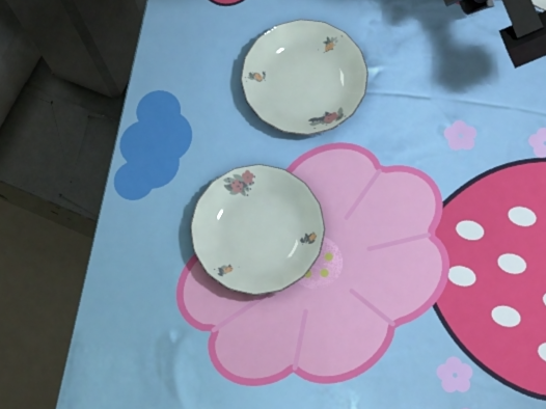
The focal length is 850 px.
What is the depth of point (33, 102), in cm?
132.1
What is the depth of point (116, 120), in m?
1.301
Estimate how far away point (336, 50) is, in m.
0.790
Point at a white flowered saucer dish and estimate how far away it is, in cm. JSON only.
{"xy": [278, 73], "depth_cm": 79.1}
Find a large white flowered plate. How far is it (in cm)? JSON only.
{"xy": [265, 251], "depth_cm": 73.5}
